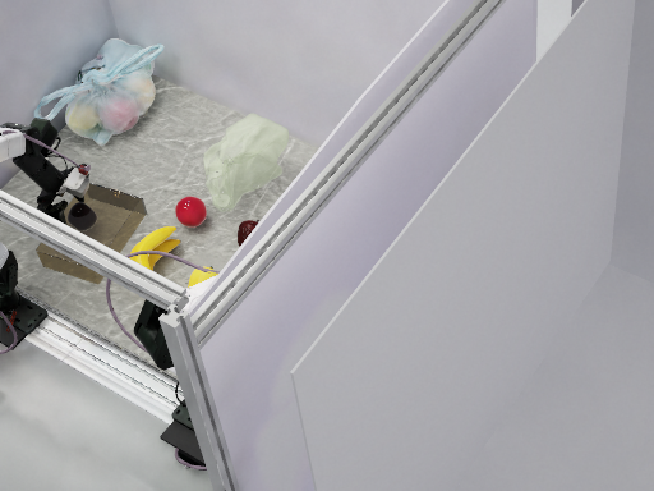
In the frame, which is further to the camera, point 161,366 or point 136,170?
point 136,170

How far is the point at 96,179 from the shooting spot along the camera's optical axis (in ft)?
11.266

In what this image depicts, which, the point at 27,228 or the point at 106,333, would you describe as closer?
the point at 27,228

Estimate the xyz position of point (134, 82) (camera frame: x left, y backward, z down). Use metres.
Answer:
(0.477, -3.499, -0.404)

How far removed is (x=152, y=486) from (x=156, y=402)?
204mm

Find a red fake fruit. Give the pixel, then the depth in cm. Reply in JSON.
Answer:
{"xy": [188, 215], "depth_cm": 325.8}

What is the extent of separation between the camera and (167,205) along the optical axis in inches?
132.24

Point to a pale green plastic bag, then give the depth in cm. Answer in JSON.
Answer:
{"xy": [256, 145], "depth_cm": 327.3}

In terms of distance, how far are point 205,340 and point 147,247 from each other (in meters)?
1.260

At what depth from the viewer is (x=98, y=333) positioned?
3139mm

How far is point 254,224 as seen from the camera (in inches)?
126.48

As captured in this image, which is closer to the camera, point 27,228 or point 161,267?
point 27,228

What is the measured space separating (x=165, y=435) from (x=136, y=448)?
0.066 meters

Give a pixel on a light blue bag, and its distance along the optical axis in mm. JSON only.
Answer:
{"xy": [91, 108], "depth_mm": 3464}

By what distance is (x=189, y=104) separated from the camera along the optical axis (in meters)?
3.568

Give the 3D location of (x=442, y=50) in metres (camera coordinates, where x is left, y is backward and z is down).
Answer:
(-0.185, -2.259, -0.312)

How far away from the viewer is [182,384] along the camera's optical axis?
78.84 inches

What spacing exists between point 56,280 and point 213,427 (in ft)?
4.076

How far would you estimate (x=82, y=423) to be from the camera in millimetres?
2987

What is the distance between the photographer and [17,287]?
3.246 metres
